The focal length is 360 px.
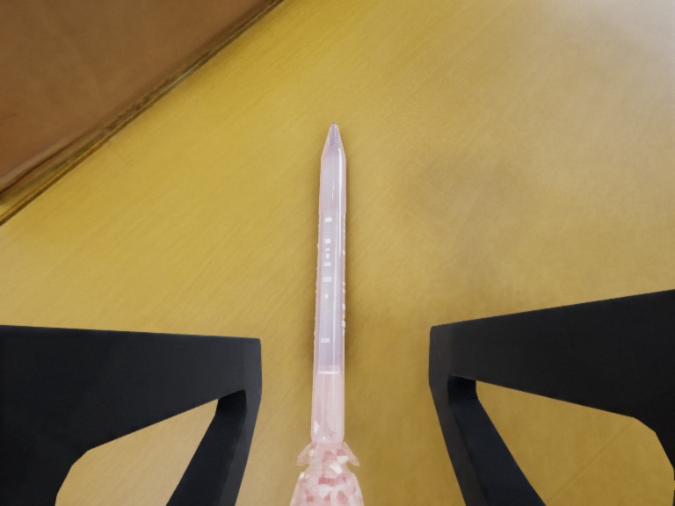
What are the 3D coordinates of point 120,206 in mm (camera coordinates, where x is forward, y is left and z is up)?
(158, 94, 20)

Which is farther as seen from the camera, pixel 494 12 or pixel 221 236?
pixel 494 12

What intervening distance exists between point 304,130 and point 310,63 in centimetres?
4.4

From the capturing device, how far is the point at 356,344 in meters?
0.137

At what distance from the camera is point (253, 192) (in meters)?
0.161

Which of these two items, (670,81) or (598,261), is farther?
(670,81)

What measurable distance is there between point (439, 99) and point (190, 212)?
131 mm

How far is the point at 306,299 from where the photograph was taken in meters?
0.143

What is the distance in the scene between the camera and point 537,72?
190 mm

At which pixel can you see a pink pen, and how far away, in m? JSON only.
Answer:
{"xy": [318, 480], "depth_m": 0.104}

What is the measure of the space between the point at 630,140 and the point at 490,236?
0.298ft

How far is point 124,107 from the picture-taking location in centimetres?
17.2

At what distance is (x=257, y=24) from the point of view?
203mm

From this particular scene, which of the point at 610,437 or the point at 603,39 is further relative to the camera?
the point at 603,39

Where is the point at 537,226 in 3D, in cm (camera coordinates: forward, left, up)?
(15.6, -8.6, 1.1)

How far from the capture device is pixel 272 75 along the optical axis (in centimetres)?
18.8

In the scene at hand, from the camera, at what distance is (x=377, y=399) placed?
0.129 meters

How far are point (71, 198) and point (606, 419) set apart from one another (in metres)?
0.228
